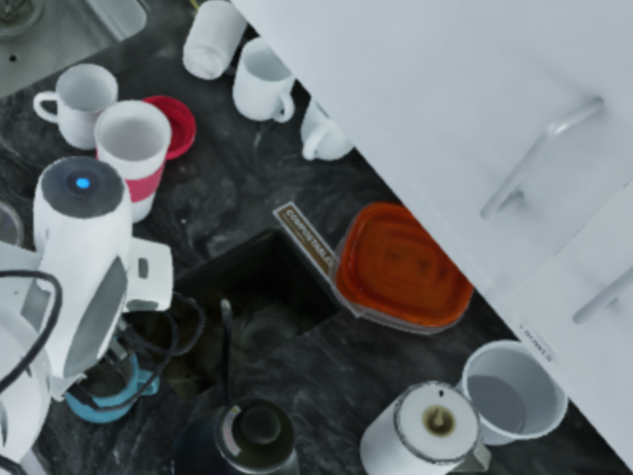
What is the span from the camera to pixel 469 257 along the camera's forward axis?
0.722m

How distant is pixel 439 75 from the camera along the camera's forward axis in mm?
658

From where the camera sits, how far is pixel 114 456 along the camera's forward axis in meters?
1.056

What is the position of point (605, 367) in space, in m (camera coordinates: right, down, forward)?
(0.179, 0.087, 0.663)

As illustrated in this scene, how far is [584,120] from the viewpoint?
583mm

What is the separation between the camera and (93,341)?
73.2 cm

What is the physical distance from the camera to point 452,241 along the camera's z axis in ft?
2.393

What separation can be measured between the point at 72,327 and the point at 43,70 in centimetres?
86.7

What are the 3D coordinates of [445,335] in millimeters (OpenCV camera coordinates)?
(151, 126, 1236)

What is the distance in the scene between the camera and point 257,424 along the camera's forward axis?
3.004 feet

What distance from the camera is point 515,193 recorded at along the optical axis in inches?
25.48

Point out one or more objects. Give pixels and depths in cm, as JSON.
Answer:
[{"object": "white cup", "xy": [204, 48], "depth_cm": 129.5}]
